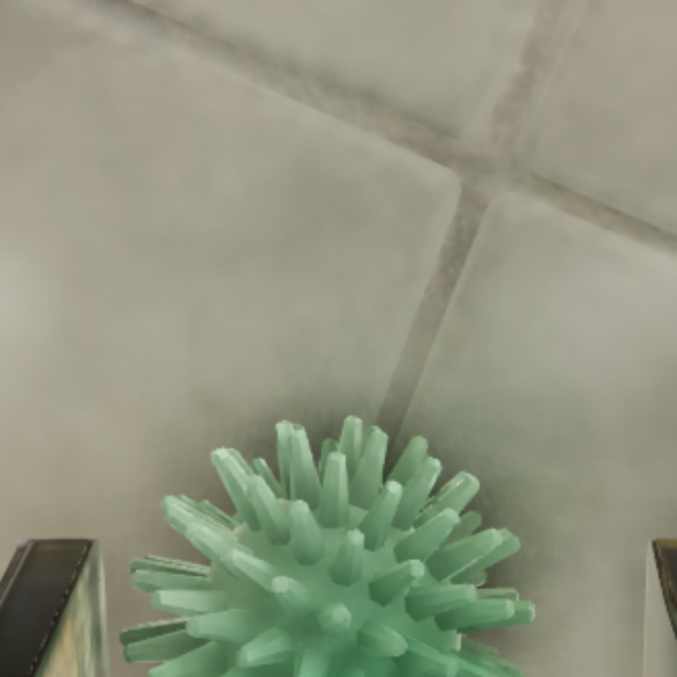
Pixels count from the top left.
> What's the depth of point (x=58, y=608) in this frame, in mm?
Approx. 149 millimeters
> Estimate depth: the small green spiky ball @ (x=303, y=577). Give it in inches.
Approx. 6.3 inches
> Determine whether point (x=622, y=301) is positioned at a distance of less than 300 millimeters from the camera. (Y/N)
Y
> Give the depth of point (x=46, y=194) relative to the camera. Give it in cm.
Approx. 18.2 centimeters
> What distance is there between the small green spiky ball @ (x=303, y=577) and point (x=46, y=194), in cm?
Approx. 5.1 centimeters
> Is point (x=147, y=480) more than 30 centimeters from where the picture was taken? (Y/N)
N
